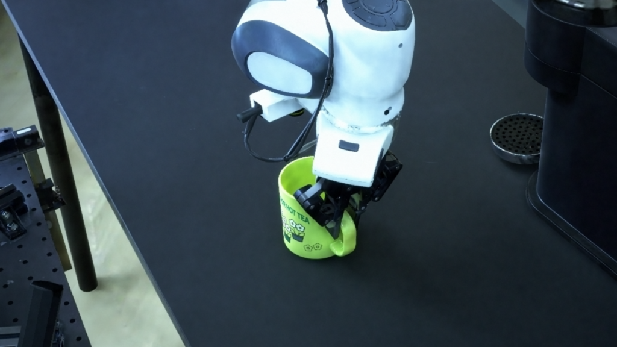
Tell me the distance from the viewpoint to point (60, 312). Give it in cm. Round it. Just the number.
133
How far is point (353, 154) from me, looking through this camera? Give it in cm. Round it. Just the number.
117
As seen in the photo, which lies farther from the camera: point (302, 247) or point (244, 51)?
point (302, 247)
Is it the case that point (590, 13) is closer to the camera than point (21, 118)?
yes
